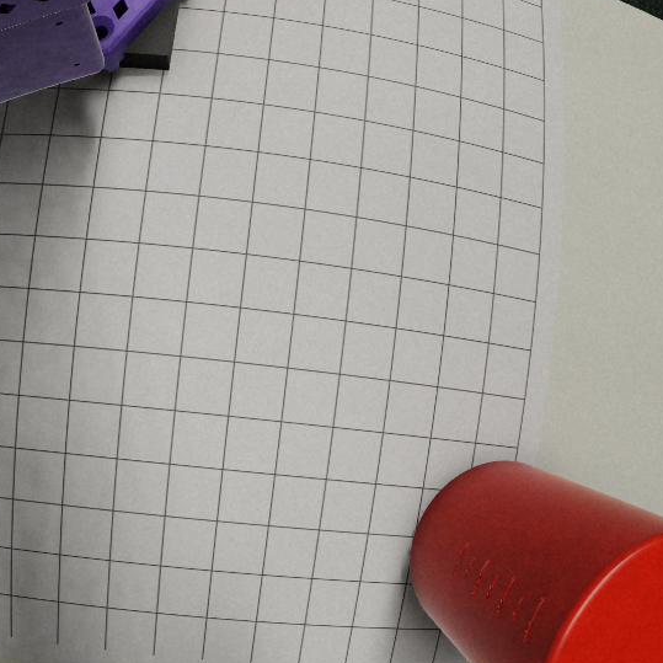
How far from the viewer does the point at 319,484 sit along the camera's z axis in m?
0.20

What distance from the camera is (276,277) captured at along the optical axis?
8.03 inches

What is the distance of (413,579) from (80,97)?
0.653ft

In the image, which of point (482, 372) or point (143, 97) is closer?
point (143, 97)

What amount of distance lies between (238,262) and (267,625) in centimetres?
12.3

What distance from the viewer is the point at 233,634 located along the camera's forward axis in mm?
197

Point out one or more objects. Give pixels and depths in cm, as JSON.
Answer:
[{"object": "red cylinder", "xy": [602, 629], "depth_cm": 12.0}]

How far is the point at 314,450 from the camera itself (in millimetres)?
205

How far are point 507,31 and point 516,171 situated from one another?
0.192ft

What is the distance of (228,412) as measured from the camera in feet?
0.65

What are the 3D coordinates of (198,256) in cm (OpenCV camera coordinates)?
(-4.2, -2.4, 19.9)

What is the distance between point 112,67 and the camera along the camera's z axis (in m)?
0.19

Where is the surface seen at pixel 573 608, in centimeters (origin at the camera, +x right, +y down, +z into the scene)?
(5.3, 5.6, 12.0)

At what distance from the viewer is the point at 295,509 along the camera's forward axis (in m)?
0.20

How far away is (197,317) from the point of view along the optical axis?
198 mm

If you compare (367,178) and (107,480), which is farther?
(367,178)

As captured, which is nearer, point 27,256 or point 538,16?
point 27,256

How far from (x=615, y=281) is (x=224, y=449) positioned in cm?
16.0
